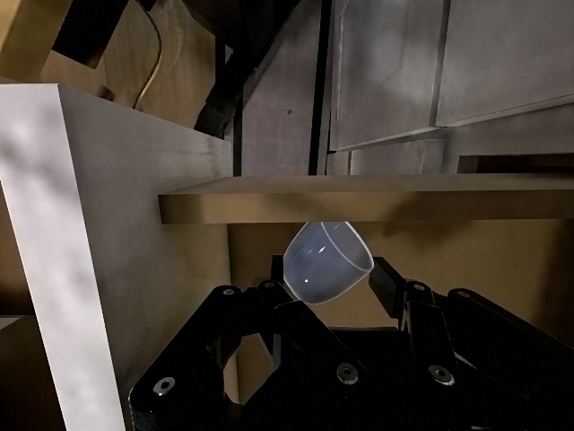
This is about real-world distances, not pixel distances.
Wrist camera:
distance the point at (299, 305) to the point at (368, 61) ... 0.470 meters
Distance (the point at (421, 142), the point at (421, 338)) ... 0.224 meters
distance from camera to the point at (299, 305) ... 0.094 meters
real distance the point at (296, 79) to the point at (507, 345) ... 0.897 meters
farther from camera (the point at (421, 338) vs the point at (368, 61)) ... the point at (368, 61)
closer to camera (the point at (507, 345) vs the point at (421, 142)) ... the point at (507, 345)
